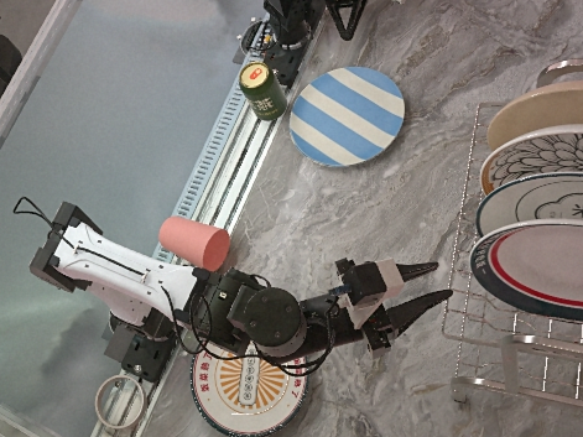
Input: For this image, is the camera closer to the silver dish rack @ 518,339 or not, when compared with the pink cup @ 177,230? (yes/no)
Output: yes
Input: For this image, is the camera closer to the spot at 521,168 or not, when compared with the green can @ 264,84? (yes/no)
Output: yes
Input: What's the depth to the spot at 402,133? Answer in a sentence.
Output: The spot at 402,133 appears at a camera distance of 1.35 m.
